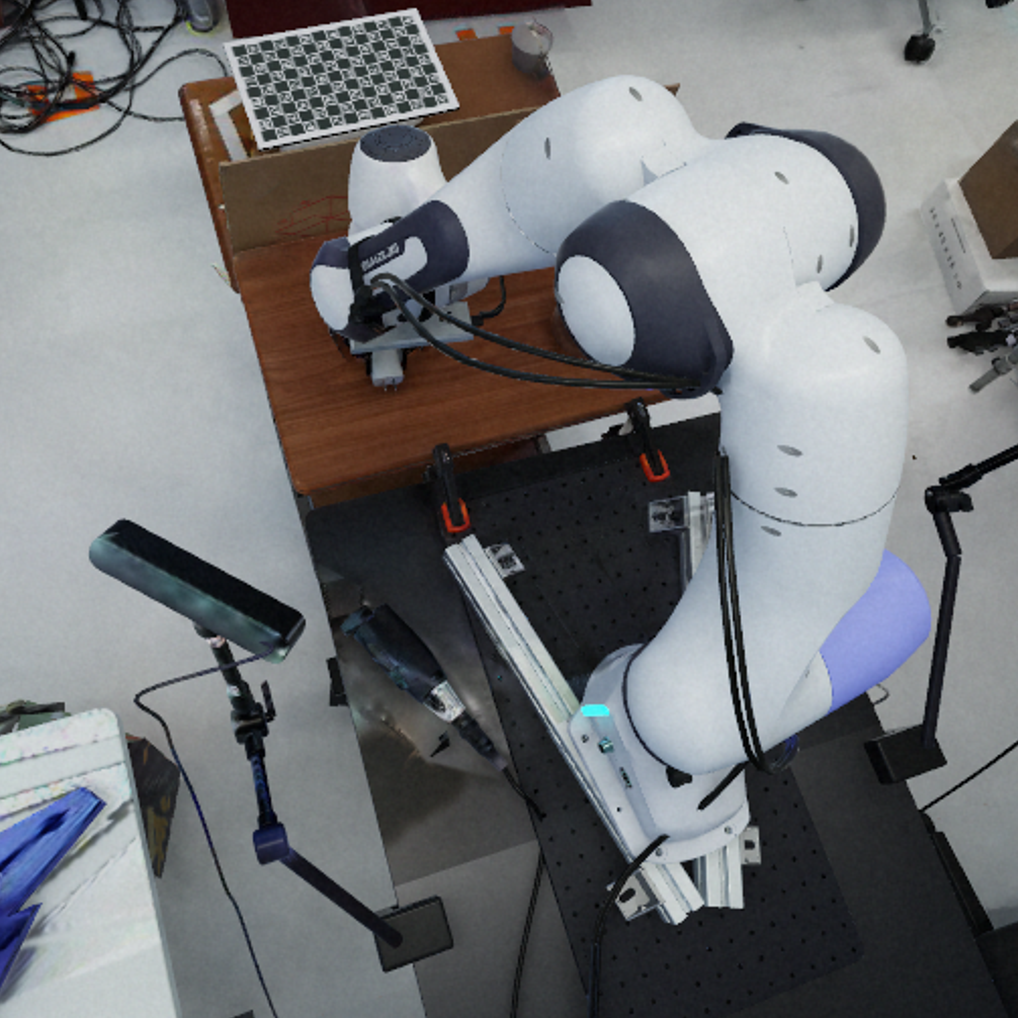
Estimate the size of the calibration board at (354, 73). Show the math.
Physical size ≈ 29.8 cm
Endpoints: (241, 97), (436, 56)
Size in the image = sqrt((436 - 241)^2 + (97 - 56)^2) = 199 px
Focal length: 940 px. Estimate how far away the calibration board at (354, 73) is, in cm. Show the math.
Depth = focal length * physical size / size in the image = 940 * 29.8 / 199 = 140.8 cm
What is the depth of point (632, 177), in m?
0.581
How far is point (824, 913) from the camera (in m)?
1.018
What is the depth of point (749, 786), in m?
1.060
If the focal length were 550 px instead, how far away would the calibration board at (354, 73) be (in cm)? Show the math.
Depth = focal length * physical size / size in the image = 550 * 29.8 / 199 = 82.4 cm
